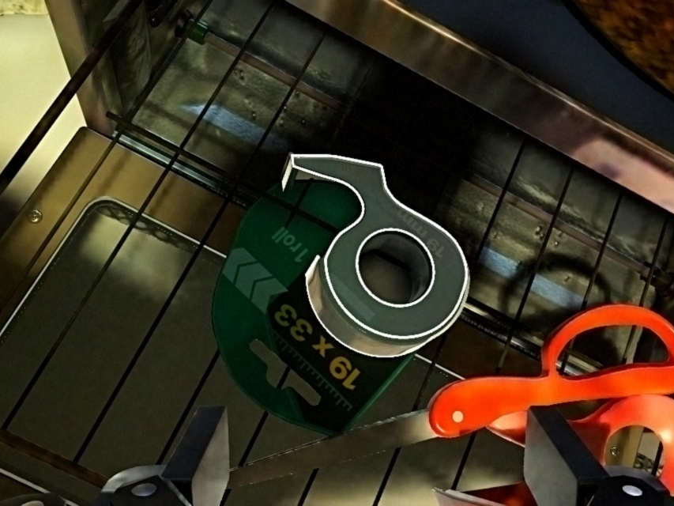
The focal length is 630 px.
- How far does the camera sit from the scissors at pixel 634,398 in cm? Digits only.
= 26.3
- How far does the camera sit from point 205,201 in cm? Digits only.
= 33.3
- How far does the camera sit from point 338,76 in cm? Digits only.
= 38.1
- How far does the camera sit from point 227,364 in cm? Digits only.
= 24.2
